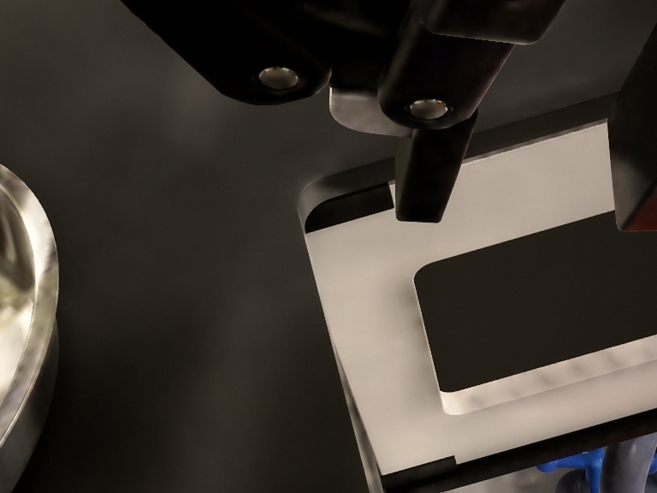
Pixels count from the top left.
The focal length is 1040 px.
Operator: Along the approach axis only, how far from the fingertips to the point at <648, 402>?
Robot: Roughly 196 mm
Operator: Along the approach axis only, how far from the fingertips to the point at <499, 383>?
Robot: Roughly 180 mm
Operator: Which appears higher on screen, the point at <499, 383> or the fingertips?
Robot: The fingertips
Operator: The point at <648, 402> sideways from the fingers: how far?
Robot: Right: 83 mm
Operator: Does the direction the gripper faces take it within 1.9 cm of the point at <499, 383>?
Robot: No
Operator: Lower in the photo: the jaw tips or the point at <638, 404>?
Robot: The point at <638, 404>
